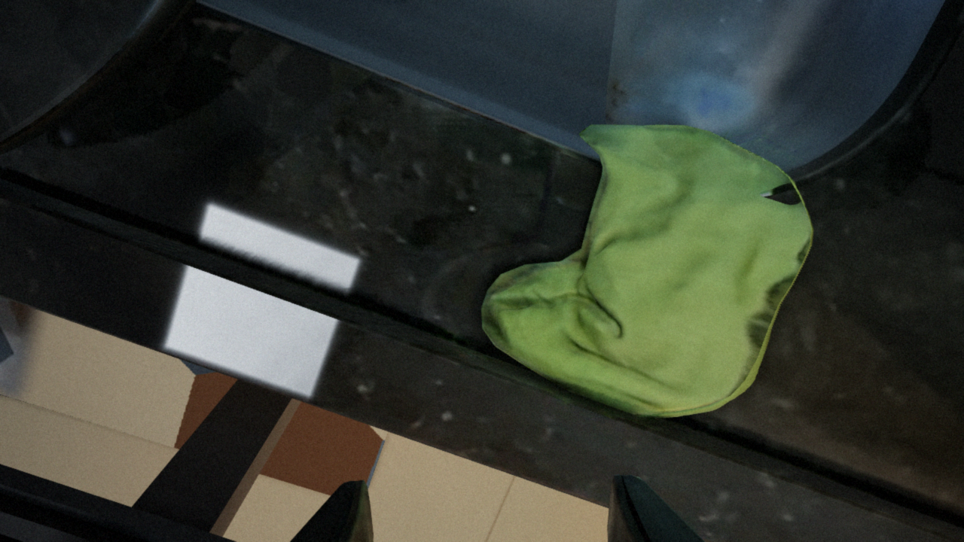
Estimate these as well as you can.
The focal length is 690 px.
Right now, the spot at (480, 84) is 34.9 centimeters from the gripper tips.
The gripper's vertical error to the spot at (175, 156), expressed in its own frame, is 1.4 centimeters down.
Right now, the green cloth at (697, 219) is 23.5 centimeters from the gripper tips.
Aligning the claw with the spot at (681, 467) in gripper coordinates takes 9.7 centimeters to the right and 15.2 centimeters down.
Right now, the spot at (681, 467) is 25.3 centimeters from the gripper tips.
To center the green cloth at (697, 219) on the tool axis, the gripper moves 9.8 centimeters to the right and 3.9 centimeters down.
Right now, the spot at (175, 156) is 26.2 centimeters from the gripper tips.
